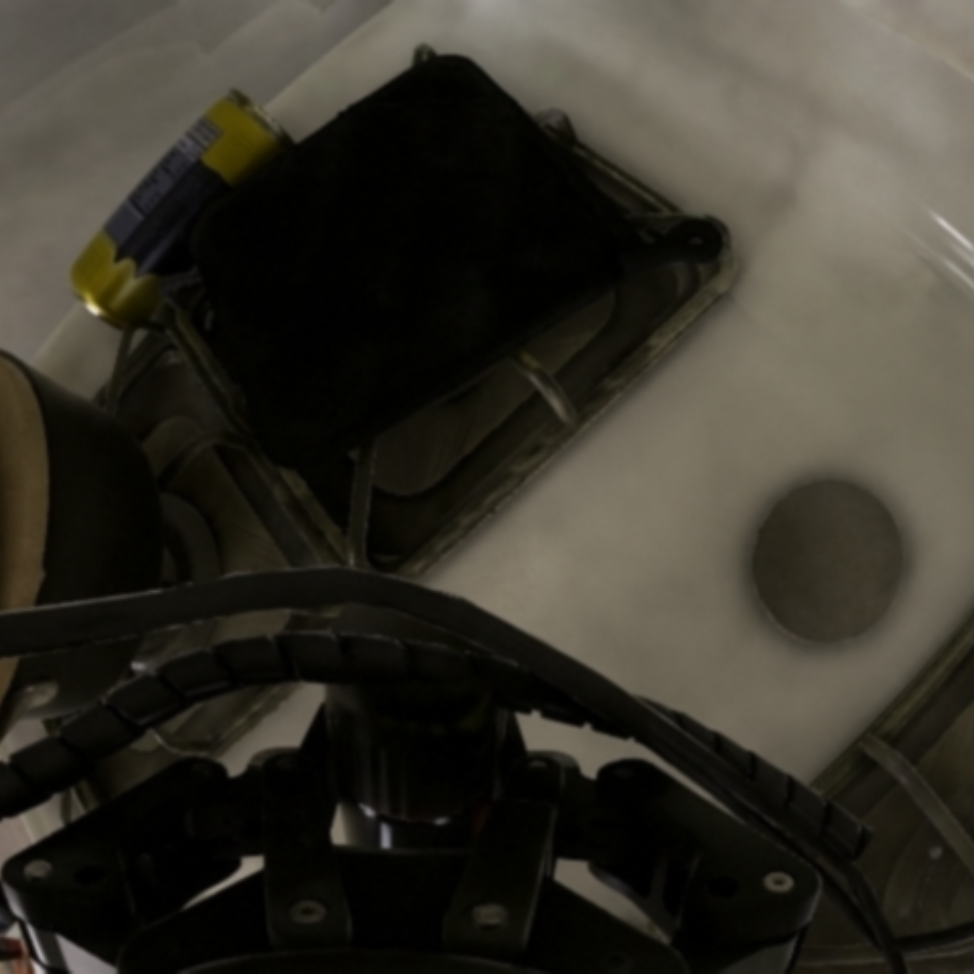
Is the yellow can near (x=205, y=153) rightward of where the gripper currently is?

Nope

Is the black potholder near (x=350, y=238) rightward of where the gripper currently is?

Nope

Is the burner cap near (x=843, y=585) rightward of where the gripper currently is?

Yep

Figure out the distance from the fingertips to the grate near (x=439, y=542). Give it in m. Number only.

0.101

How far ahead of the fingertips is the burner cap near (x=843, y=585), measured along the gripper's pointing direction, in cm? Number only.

3.4

